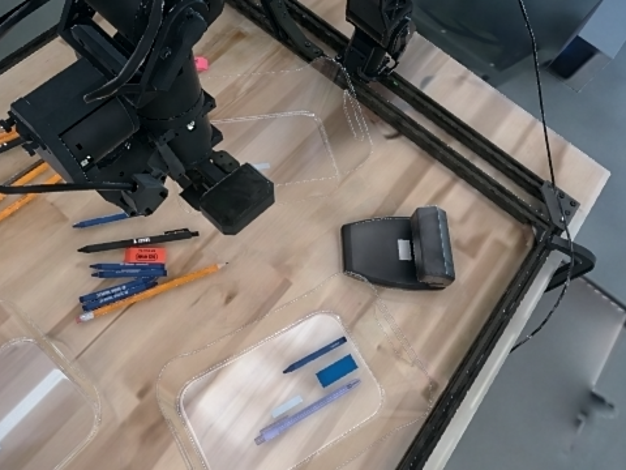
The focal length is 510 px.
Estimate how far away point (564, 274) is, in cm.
75.8
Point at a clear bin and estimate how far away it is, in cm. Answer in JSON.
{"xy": [202, 419], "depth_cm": 57.2}
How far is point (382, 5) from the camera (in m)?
0.605
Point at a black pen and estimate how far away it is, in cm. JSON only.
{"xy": [134, 243], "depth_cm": 63.2}
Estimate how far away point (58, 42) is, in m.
0.740
